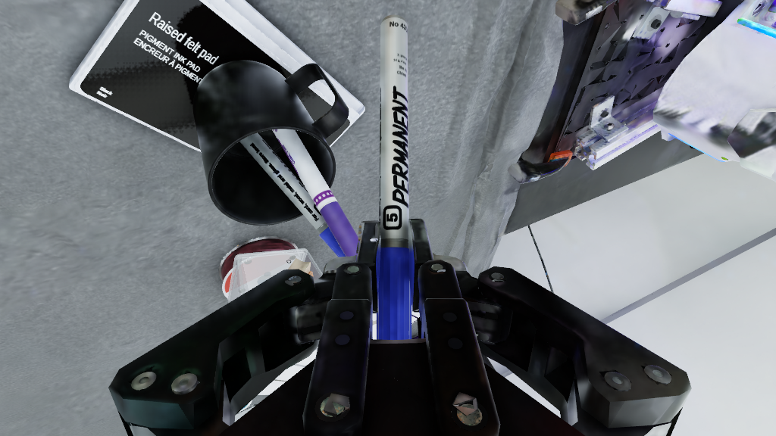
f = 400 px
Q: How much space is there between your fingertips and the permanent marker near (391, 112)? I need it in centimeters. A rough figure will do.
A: 6 cm.
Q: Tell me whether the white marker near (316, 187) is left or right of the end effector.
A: Left.
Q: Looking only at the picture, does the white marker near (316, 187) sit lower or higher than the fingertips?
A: Higher.
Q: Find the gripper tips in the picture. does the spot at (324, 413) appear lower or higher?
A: Lower.
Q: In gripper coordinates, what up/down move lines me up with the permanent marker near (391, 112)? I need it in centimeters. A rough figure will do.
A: Up: 5 cm.
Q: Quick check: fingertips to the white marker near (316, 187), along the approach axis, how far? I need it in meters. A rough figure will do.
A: 0.10 m.
